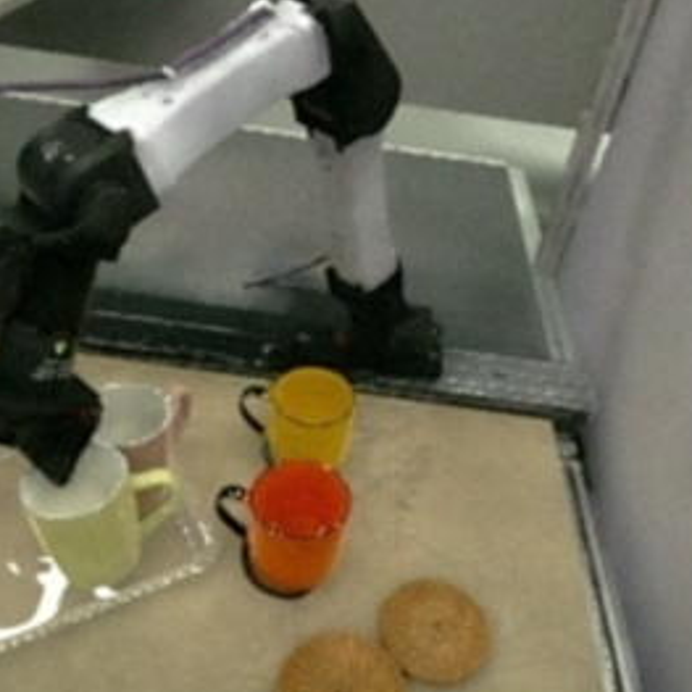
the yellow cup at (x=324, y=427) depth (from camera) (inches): 26.4
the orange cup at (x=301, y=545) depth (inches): 22.3
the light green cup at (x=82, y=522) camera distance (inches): 20.5
